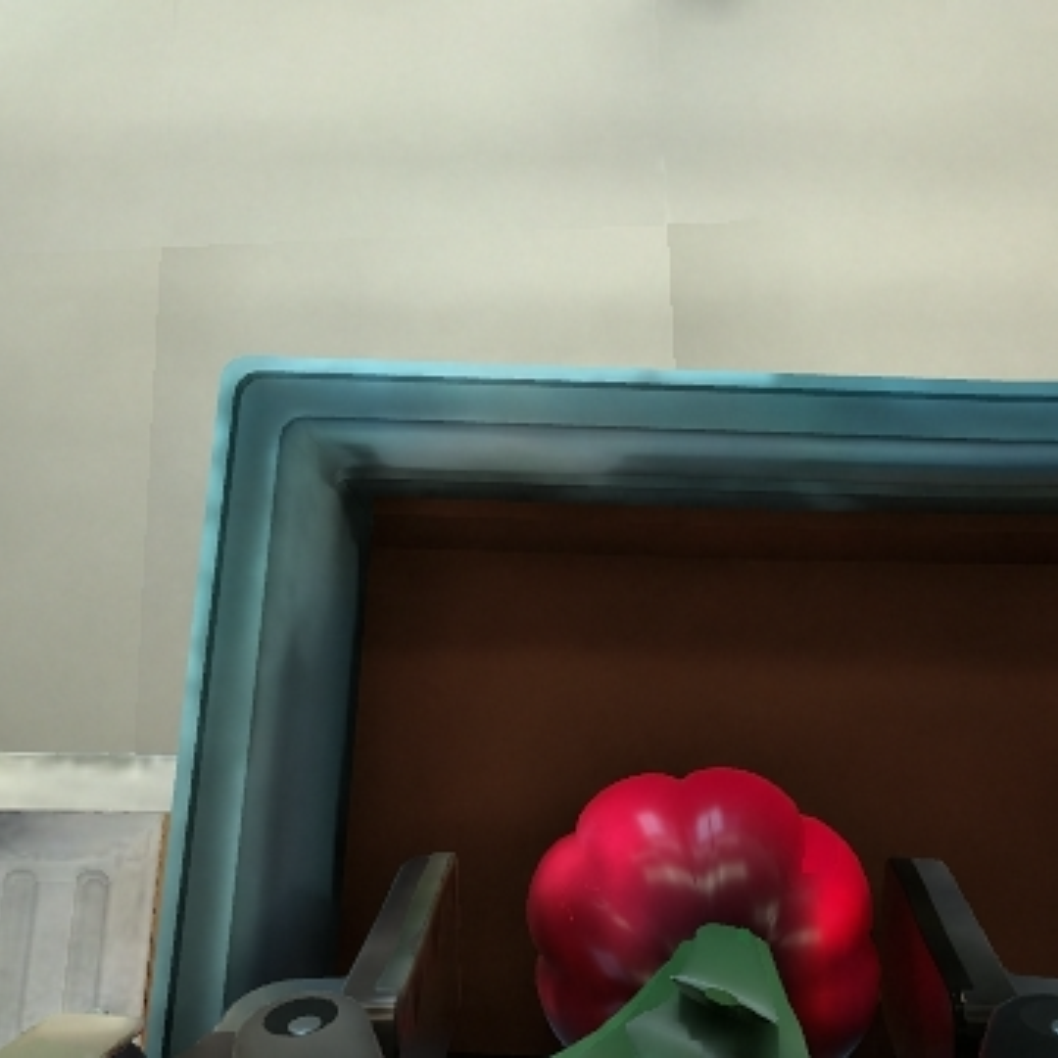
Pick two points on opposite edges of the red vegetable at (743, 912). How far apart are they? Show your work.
True size ≈ 4.2 cm
Edges: (526, 912), (872, 912)
Size in the image = 872 - 526 = 346 px
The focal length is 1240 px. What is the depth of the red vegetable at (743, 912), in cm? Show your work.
Distance from the camera = focal length * true size / size in the image = 1240 * 4.2 / 346 = 15.1 cm
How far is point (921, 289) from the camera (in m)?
0.961
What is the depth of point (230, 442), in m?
0.162
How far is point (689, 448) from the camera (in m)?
0.171
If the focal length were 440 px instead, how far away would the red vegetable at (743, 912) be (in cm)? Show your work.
Distance from the camera = focal length * true size / size in the image = 440 * 4.2 / 346 = 5.3 cm
